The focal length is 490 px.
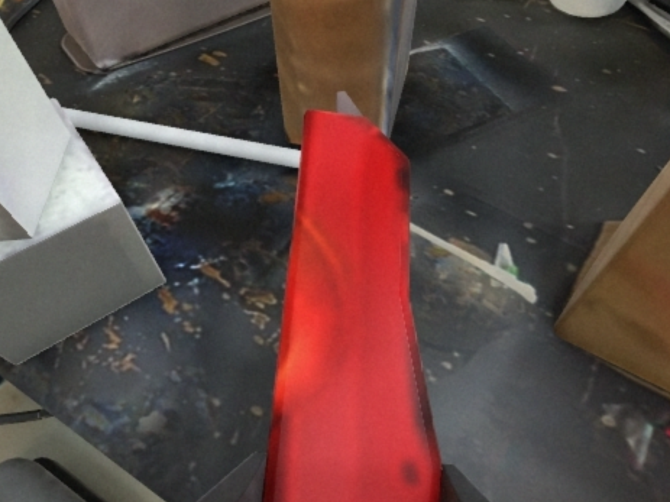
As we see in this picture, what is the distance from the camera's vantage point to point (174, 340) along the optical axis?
24.4 cm

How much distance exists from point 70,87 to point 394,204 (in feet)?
1.034

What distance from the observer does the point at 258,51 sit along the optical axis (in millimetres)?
378

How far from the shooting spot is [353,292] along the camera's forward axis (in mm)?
119

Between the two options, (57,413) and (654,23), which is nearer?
(57,413)

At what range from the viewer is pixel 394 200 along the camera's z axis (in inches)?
5.25

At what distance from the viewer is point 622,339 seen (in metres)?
0.214

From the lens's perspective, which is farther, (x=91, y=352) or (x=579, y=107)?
(x=579, y=107)

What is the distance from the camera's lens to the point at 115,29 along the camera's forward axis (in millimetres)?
353

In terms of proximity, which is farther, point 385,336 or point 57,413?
point 57,413

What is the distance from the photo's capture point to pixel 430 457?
0.325 ft

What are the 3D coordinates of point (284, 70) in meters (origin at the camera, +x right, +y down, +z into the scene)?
(-0.027, -0.097, 0.280)

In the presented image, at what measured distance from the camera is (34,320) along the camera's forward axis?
224mm

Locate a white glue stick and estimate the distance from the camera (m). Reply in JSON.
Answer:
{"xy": [217, 142], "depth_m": 0.309}

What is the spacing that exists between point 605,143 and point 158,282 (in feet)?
0.933

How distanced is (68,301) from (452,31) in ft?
1.070

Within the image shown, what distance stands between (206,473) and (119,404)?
5.4 centimetres

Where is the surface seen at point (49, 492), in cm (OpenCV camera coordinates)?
(-41.4, 35.4, 69.7)

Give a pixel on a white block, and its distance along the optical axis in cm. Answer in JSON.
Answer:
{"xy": [44, 279], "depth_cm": 21.2}
